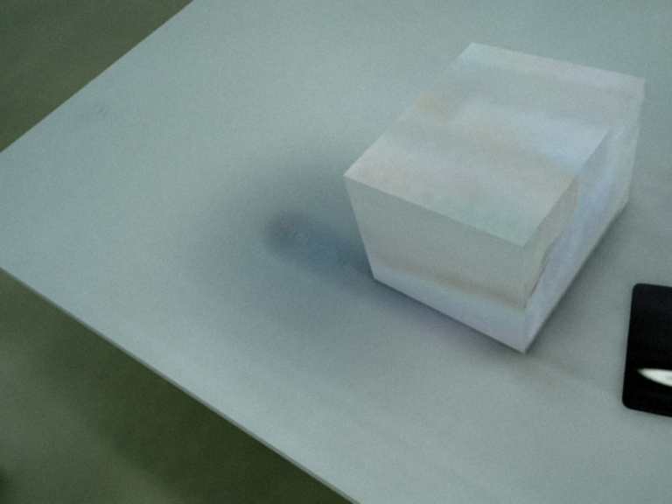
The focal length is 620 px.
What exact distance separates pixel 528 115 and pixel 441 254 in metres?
0.178

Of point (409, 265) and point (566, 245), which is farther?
point (409, 265)

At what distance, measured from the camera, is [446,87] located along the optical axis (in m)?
0.734

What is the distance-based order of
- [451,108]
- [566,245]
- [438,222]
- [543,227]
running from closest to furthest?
[543,227], [438,222], [566,245], [451,108]

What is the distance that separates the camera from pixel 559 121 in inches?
25.71

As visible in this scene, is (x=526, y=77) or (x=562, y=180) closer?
(x=562, y=180)

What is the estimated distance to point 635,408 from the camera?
2.053 feet

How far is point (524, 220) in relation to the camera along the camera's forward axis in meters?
0.579

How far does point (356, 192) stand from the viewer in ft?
2.250

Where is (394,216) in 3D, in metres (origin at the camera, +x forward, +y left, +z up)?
(0.669, -0.062, 0.038)

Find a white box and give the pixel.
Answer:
[444,190]

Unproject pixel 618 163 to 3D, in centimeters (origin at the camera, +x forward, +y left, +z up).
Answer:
(69.8, -31.6, 9.9)

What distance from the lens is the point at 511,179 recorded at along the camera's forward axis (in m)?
0.616

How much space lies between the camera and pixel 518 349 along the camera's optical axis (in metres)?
0.700

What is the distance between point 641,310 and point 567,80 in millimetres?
267

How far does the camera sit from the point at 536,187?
0.601m

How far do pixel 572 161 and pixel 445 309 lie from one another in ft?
0.753

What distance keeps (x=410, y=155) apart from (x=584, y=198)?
18.7 centimetres
